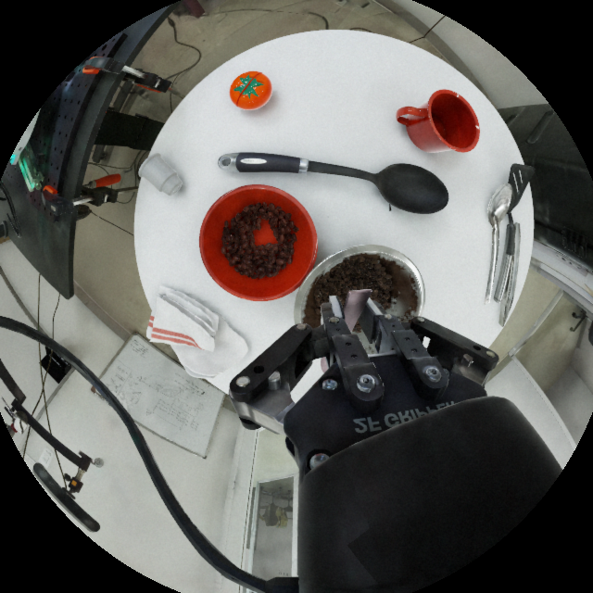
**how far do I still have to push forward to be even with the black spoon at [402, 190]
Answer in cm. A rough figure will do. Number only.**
17

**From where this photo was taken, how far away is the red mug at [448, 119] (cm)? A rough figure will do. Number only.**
20

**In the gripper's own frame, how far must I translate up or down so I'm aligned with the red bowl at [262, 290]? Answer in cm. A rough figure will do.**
down: 4

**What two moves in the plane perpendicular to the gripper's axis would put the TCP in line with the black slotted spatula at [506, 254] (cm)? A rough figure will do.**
right: 40 and up: 4

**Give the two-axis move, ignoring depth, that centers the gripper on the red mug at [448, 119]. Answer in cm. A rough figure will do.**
right: 19 and up: 25

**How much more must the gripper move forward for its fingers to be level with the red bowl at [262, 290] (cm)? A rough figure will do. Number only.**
15

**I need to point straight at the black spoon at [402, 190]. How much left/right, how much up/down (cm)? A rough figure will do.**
right: 12 and up: 11

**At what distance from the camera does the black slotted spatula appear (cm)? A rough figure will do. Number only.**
31

